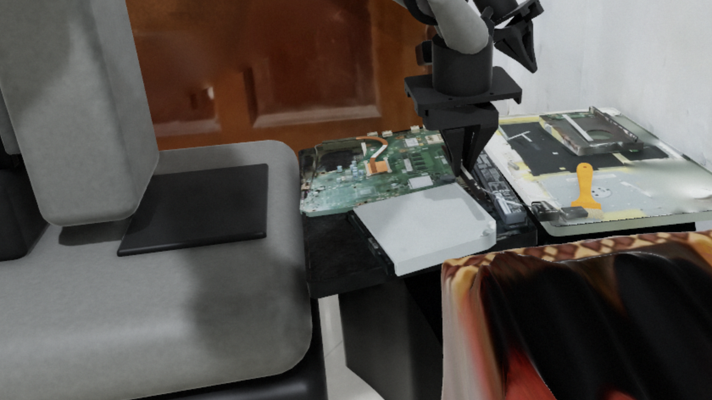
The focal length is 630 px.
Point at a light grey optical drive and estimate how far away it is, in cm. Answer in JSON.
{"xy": [395, 228], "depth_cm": 62.2}
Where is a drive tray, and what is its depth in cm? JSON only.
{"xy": [572, 122], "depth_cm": 88.1}
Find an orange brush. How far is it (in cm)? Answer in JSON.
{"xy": [594, 207], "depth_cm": 66.4}
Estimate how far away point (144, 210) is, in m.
0.721
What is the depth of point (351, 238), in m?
0.654
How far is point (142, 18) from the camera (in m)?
1.052
